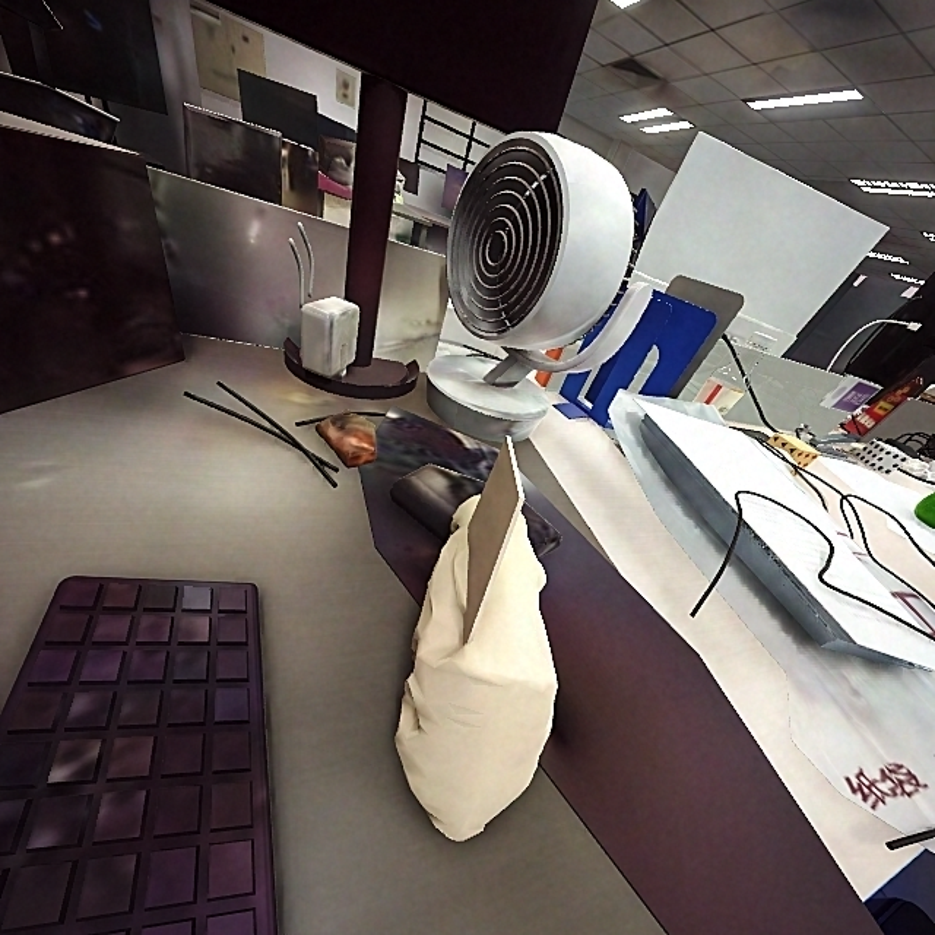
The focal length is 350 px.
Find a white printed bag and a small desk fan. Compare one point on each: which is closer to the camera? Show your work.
White printed bag: pixel (887, 726), depth: about 25.9 cm
Small desk fan: pixel (552, 301), depth: about 33.3 cm
Comparison: 25.9 < 33.3
Answer: white printed bag
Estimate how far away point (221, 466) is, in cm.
28.8
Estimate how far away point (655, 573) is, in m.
0.342
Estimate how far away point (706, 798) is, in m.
0.201
